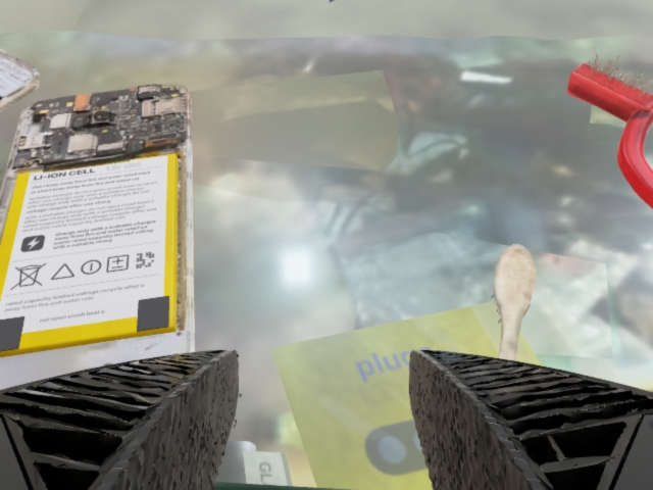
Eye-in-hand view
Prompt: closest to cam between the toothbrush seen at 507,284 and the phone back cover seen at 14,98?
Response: toothbrush

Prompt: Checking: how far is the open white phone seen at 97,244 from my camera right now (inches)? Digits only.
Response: 9.0

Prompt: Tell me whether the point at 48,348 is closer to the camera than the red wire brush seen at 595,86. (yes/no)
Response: yes

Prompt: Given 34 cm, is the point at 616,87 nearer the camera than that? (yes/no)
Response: yes

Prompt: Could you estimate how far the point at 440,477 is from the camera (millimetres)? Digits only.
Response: 98

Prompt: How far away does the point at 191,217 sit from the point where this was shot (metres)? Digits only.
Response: 0.242

